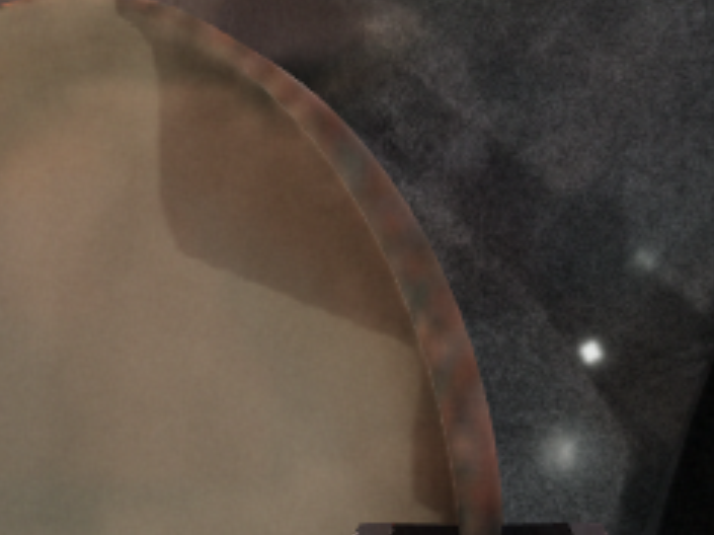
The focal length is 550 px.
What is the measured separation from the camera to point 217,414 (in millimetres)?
123

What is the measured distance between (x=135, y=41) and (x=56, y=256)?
0.189 ft

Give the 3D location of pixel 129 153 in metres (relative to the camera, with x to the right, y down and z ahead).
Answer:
(-0.048, -0.027, 0.135)

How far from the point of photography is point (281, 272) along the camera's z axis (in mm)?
112

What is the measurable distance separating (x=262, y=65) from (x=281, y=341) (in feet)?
0.170

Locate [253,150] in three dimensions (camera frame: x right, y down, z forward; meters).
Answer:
(-0.019, -0.024, 0.114)

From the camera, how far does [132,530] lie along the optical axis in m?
0.139

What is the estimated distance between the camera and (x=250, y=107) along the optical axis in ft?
0.370

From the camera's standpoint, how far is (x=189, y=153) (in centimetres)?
12.4

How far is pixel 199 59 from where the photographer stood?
0.379 ft

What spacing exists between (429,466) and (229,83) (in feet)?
0.270

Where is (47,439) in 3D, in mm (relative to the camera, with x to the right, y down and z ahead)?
(-71, 40, 155)

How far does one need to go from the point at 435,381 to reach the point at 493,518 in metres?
0.022

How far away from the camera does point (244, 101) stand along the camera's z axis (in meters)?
0.113

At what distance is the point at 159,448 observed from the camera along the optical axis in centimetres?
13.3

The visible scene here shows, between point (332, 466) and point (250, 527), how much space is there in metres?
0.025

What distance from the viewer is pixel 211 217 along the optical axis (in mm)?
122
